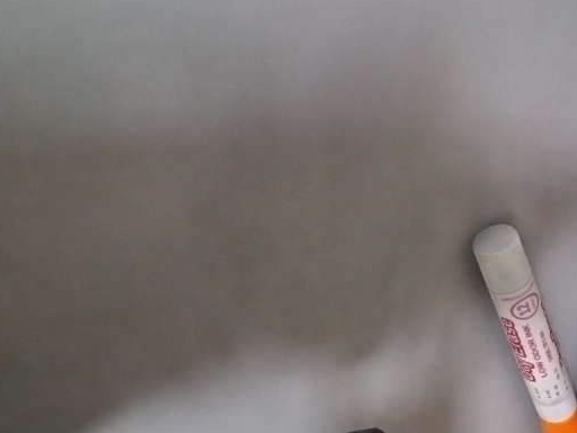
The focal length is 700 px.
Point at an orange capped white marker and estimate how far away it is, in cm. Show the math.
Location: (559, 400)
Edge pixels: (505, 332), (547, 315)
Span in pixels = √((547 − 505)² + (332 − 315)²) = 45 px
Actual span ≈ 1.6 cm
Distance = focal length × actual span / span in pixels = 700 × 1.6 / 45 = 24.9 cm
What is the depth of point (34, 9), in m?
0.138
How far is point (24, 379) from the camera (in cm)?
16.6
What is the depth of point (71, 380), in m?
0.173
